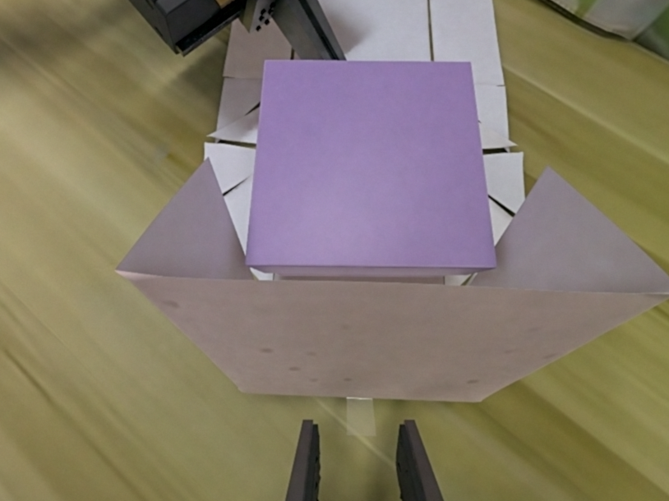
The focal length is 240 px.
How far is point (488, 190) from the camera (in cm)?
18.3
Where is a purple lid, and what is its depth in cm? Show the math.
Pixel: (357, 152)
Edge pixels: (254, 166), (484, 168)
Apparent size = sqrt((484 - 254)^2 + (168 - 166)^2) = 230 px
Actual size ≈ 11.8 cm
Depth = focal length * actual size / apparent size = 240 * 11.8 / 230 = 12.3 cm
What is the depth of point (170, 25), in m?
0.129
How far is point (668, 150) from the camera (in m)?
0.200
